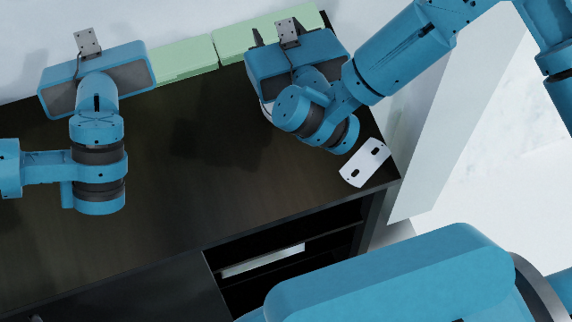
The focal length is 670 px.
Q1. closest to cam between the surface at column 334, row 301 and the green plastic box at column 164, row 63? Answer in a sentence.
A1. Of the surface at column 334, row 301 and the green plastic box at column 164, row 63, nearest the camera position is the surface at column 334, row 301.

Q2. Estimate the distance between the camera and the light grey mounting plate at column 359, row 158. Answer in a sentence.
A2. The light grey mounting plate at column 359, row 158 is at a depth of 1054 millimeters.

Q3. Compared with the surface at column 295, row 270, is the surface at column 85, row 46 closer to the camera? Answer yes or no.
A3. yes

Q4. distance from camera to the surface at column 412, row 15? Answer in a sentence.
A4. In camera coordinates, the surface at column 412, row 15 has a depth of 705 millimeters.

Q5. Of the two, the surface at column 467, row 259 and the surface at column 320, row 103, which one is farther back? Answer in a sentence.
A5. Between the surface at column 467, row 259 and the surface at column 320, row 103, the one lying at greater depth is the surface at column 320, row 103.

